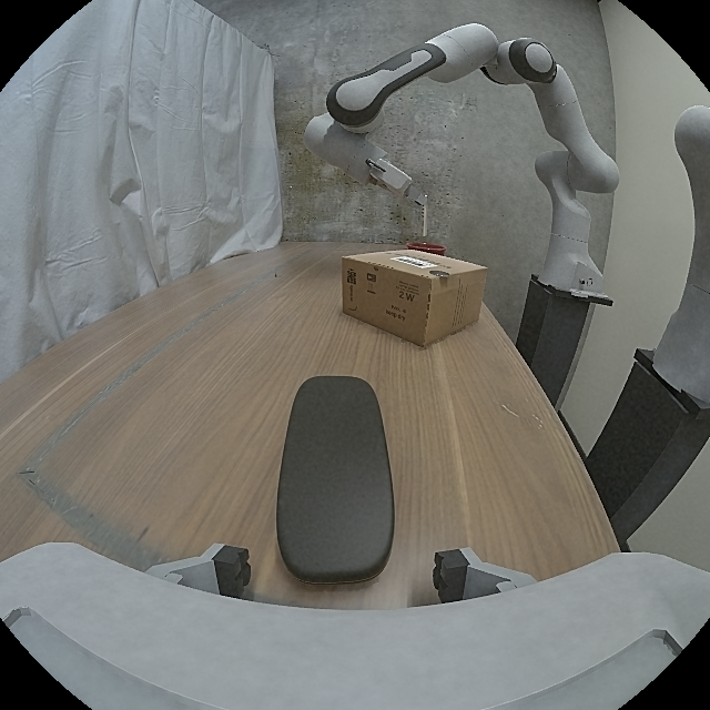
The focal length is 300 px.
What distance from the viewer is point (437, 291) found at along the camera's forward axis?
0.33m

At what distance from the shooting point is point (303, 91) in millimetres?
937

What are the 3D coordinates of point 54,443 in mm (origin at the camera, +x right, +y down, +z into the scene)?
(-279, 82, 176)

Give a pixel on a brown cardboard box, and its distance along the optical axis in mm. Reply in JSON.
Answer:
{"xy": [395, 300], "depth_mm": 364}

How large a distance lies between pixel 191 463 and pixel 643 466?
565mm

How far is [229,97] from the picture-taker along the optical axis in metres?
0.69

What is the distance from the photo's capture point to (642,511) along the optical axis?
0.32 m

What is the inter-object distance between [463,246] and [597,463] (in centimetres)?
99.8

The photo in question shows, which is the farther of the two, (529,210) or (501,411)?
(529,210)

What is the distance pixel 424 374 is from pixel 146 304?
552mm

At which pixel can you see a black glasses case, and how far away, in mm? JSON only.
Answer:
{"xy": [356, 479], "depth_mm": 149}

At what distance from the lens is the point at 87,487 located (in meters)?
0.15

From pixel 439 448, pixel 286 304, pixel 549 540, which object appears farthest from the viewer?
pixel 286 304

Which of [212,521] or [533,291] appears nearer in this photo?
[212,521]

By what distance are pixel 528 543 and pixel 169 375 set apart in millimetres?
354

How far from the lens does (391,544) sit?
12.2 cm

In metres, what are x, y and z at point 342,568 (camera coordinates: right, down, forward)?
(-0.006, 0.094, 0.111)

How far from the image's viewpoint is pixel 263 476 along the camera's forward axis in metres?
0.19

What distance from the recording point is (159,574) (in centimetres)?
6.7
